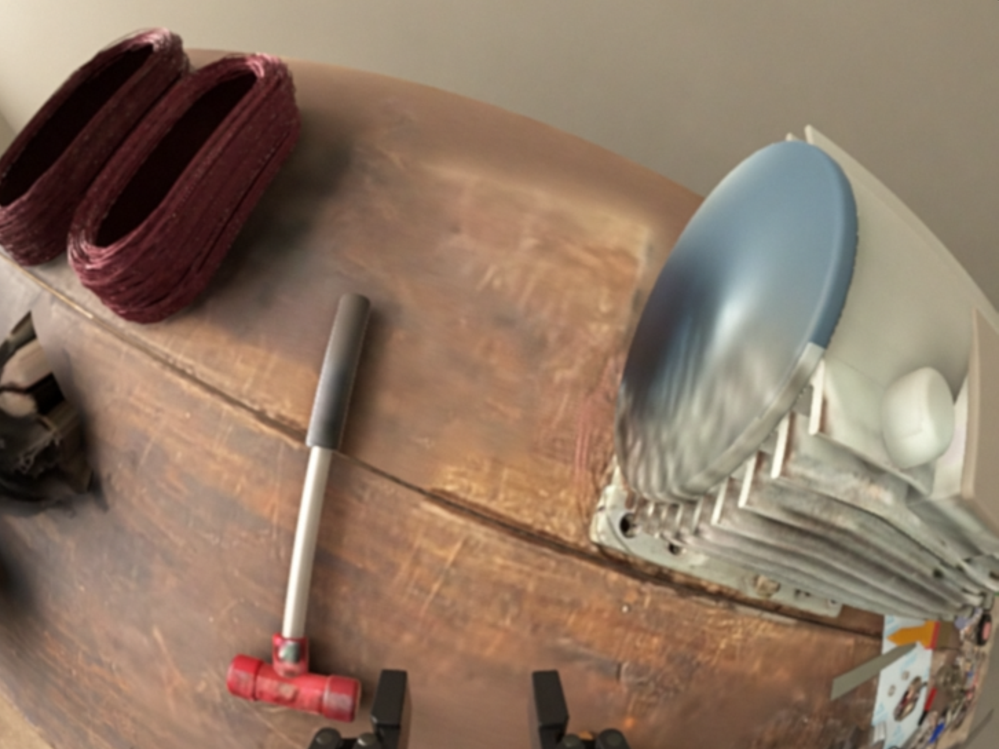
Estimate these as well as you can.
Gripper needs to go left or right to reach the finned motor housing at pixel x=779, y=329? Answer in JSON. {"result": "right"}
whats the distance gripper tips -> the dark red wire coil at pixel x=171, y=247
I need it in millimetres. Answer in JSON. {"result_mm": 323}
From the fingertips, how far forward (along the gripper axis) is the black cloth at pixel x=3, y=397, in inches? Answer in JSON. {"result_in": 4.6}
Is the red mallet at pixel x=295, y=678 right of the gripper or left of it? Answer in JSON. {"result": "left"}
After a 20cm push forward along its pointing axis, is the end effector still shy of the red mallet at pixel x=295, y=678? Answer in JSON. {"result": false}
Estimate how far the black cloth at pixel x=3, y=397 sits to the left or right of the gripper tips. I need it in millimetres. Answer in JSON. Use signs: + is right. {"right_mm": -352}
